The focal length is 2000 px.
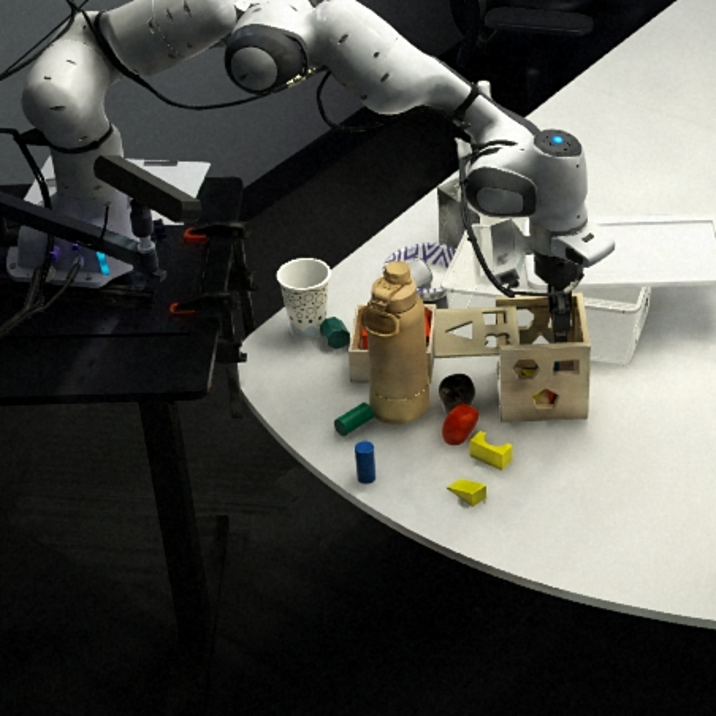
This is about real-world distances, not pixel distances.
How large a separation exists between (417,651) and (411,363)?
833 millimetres

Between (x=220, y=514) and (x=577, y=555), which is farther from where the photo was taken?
(x=220, y=514)

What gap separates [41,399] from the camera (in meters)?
3.003

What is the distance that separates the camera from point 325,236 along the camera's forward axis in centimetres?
480.3

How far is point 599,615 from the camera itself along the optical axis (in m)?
3.735

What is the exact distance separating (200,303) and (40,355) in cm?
25.9

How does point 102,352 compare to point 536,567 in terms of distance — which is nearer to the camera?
point 536,567

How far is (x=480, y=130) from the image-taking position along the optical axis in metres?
2.990

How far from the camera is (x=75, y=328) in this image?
311.8 cm

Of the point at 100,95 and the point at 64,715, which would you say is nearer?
the point at 100,95

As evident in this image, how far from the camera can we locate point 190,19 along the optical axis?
9.350 feet

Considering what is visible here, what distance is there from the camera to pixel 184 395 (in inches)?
117.57

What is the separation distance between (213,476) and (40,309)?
1153mm

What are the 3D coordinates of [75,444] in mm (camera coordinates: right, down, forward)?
(-599, 183, 4235)

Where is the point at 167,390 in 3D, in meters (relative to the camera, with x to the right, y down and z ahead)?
(-0.286, 0.049, 2.987)

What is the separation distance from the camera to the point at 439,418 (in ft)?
10.257

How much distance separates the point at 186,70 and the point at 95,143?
154.2cm
